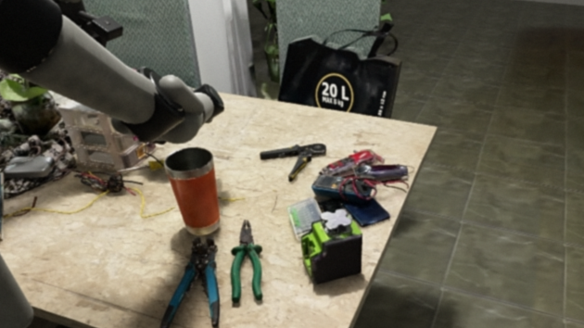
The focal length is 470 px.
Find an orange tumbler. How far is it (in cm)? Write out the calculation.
Pixel: (183, 178)
Endpoints: (184, 148), (212, 231)
Apparent size = √((212 − 184)² + (231 − 148)²) = 88 px
Actual size ≈ 17.1 cm
Depth = focal length × actual size ÷ apparent size = 470 × 17.1 ÷ 88 = 91.3 cm
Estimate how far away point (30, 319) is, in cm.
66.4
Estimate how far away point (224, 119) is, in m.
1.349
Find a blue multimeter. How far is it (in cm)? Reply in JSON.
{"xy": [331, 184], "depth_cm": 102.3}
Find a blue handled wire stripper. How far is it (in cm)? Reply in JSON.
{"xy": [199, 266], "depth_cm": 84.3}
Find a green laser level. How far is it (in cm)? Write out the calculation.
Pixel: (329, 262)
Endpoints: (323, 212), (340, 278)
Apparent size = √((340 − 323)² + (278 − 212)²) = 68 px
Actual size ≈ 12.4 cm
Depth = focal length × actual size ÷ apparent size = 470 × 12.4 ÷ 68 = 85.7 cm
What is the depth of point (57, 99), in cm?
126.1
